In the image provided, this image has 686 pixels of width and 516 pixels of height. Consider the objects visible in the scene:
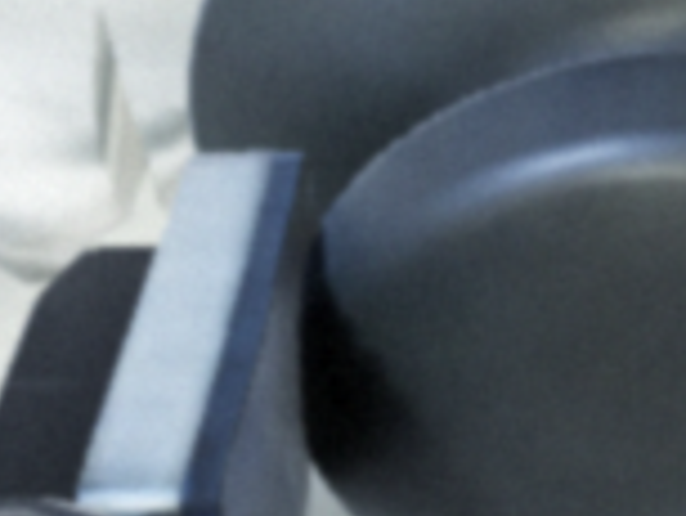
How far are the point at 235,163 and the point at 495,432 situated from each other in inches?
0.82

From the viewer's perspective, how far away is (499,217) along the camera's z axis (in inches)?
5.26

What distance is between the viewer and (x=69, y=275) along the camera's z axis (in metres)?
0.145

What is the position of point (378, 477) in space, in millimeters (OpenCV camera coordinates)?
(2, 12, 149)

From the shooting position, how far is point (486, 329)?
0.137 metres

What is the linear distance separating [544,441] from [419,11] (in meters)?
0.025

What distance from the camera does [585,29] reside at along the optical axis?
0.143 m

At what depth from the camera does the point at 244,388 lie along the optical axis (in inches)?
5.01

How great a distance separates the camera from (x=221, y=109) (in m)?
0.159

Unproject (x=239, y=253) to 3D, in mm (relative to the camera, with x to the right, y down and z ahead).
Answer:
(-5, 0, 139)

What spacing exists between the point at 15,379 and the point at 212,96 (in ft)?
0.094

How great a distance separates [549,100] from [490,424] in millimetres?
18

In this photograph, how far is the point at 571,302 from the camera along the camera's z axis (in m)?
0.135

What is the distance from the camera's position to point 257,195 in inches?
5.68

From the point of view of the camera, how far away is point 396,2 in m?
0.147

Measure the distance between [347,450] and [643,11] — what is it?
1.14 inches

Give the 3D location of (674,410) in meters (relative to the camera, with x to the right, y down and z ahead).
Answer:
(0.017, 0.008, 0.137)
